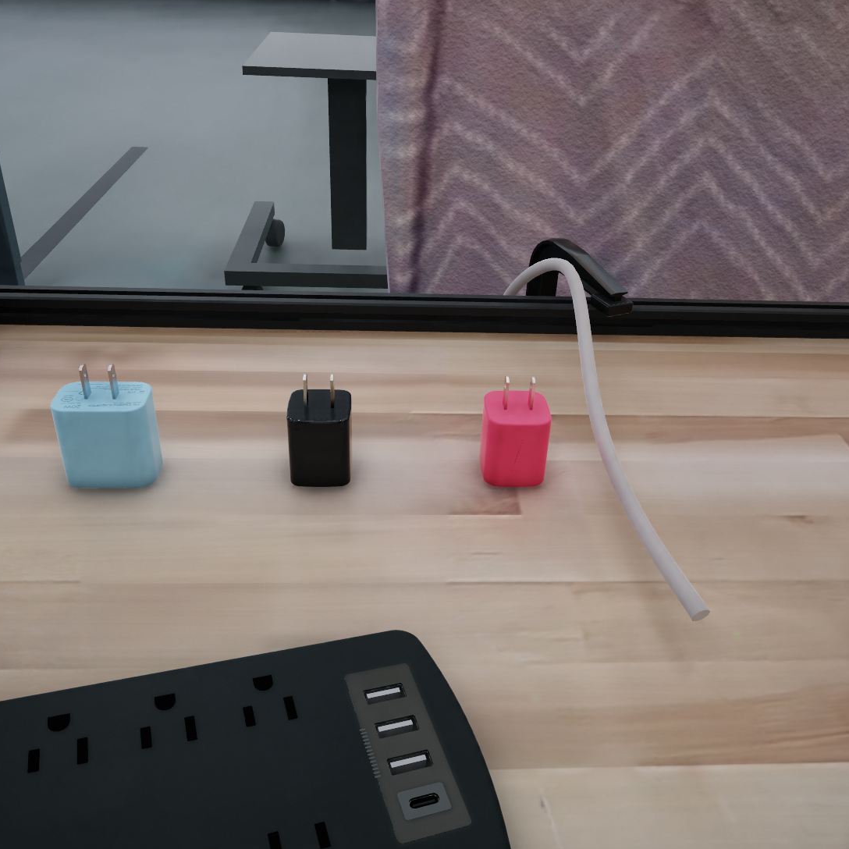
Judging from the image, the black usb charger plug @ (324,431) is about 48 millimetres long.
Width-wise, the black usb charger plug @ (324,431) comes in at 30 millimetres.
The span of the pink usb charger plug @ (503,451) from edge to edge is 35 millimetres.
